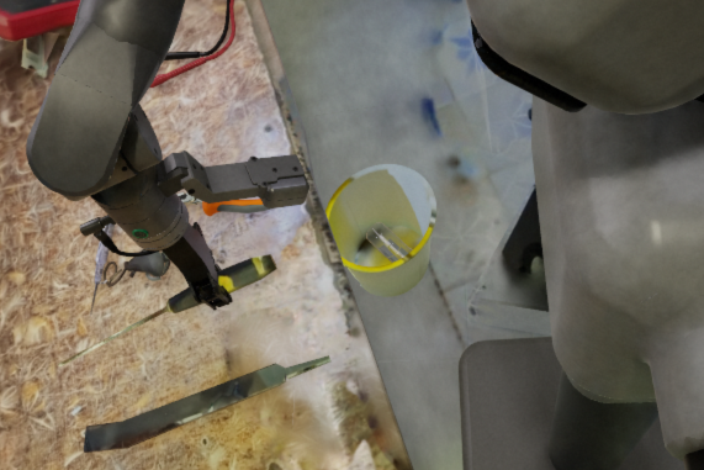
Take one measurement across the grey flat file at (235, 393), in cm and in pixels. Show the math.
Physical span: about 28.9 cm
Edge pixels: (83, 444), (324, 364)
Apparent span = sqrt((324 - 83)^2 + (444 - 364)^2) = 254 px
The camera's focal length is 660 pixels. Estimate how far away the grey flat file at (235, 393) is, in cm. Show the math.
Distance = focal length * physical span / apparent span = 660 * 28.9 / 254 = 75.1 cm
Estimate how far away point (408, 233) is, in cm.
184.4
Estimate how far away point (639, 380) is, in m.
0.42
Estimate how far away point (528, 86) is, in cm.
26.8
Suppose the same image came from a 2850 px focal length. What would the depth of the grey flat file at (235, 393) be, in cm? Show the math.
Distance = focal length * physical span / apparent span = 2850 * 28.9 / 254 = 324.3 cm
